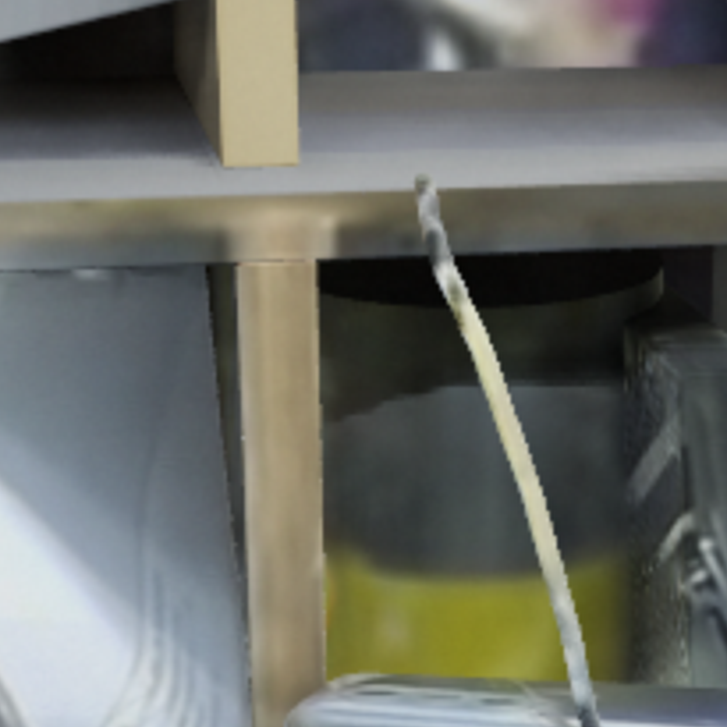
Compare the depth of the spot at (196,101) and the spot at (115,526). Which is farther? the spot at (196,101)
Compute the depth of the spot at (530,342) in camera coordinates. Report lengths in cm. ~43.8 cm
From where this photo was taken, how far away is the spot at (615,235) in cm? ~37.1 cm
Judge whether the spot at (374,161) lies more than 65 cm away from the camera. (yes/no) no
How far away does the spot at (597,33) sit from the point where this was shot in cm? ~51.6 cm
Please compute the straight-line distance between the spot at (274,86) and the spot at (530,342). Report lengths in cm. ~8.9 cm
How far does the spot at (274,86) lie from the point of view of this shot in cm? ~38.0 cm
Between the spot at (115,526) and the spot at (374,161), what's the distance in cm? ~8.3 cm
